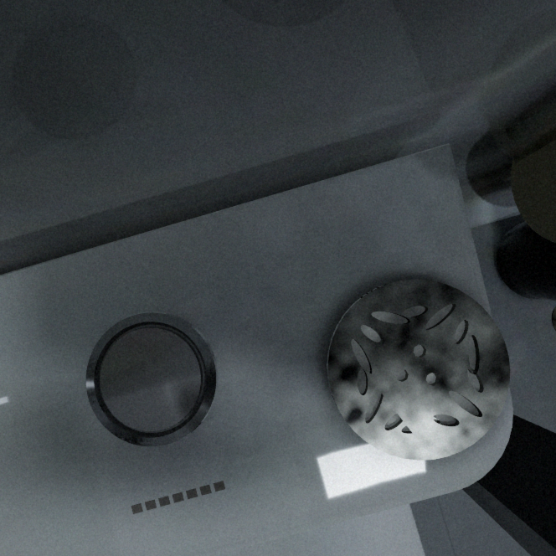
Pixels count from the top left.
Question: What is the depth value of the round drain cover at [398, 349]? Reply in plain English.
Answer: In camera coordinates, the round drain cover at [398, 349] has a depth of 157 mm.

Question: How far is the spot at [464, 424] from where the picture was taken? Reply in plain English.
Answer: The distance between the camera and the spot at [464, 424] comes out to 154 mm.

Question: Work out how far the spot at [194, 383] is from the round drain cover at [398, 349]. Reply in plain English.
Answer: The round drain cover at [398, 349] lies at a distance from the spot at [194, 383] of about 97 mm.

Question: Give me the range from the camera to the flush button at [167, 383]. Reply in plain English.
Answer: Relative to the camera, the flush button at [167, 383] sits at a depth of 160 mm.

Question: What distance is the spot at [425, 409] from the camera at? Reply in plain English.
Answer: The image puts the spot at [425, 409] at a depth of 154 mm.

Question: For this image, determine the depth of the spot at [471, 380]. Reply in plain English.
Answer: From the lens, the spot at [471, 380] is about 158 mm away.

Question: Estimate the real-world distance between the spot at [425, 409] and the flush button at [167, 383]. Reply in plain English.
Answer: The distance separating the spot at [425, 409] and the flush button at [167, 383] is roughly 121 mm.

